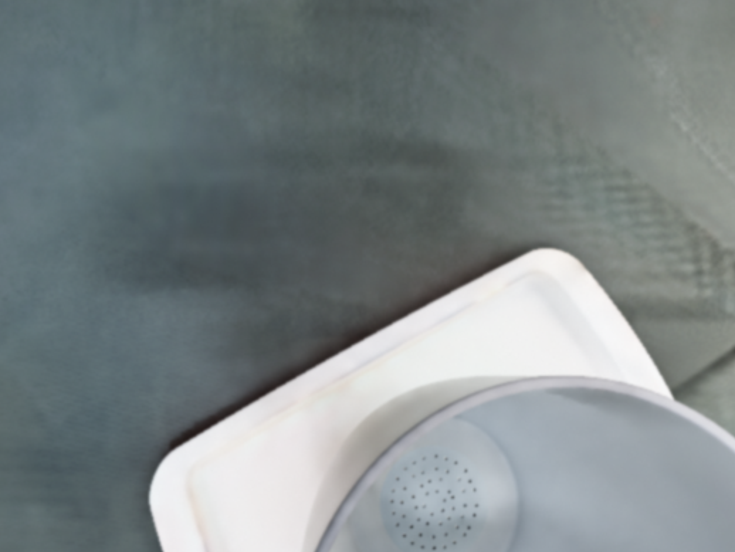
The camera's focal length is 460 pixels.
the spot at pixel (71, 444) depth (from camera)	188 mm
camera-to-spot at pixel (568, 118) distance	246 mm
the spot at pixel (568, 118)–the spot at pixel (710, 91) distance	81 mm
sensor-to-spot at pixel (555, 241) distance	236 mm
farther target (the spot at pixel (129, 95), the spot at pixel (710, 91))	the spot at pixel (710, 91)
